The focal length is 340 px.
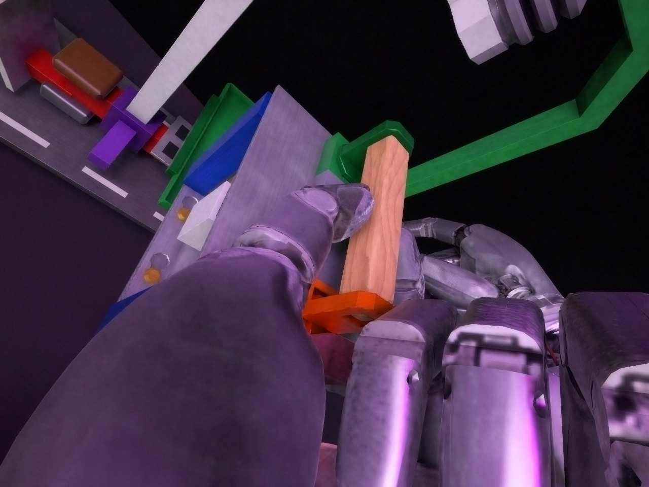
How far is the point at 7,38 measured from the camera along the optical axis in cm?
21.6

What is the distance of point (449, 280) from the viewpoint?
0.807ft

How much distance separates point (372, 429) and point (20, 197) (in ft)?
1.003

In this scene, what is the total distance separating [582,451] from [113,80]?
0.314 metres

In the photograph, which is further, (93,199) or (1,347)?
(93,199)

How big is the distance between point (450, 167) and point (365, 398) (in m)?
0.197

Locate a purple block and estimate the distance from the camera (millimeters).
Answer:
(103, 154), 245 millimeters

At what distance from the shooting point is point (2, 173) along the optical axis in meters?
0.244

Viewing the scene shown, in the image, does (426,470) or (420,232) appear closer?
(426,470)

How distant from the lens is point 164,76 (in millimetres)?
220

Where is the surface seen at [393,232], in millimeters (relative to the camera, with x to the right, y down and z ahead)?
(26, -4, 129)

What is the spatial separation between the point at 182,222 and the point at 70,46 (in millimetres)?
148

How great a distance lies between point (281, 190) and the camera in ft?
0.501

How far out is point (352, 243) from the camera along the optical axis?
128 mm

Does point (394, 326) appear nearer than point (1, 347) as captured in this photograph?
Yes

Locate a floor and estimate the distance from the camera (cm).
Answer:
[156, 266], 20.0 cm

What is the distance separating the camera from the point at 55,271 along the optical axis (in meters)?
0.254

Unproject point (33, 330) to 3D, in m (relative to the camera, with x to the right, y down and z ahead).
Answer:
(-0.205, 0.061, 0.239)

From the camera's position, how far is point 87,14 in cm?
30.7
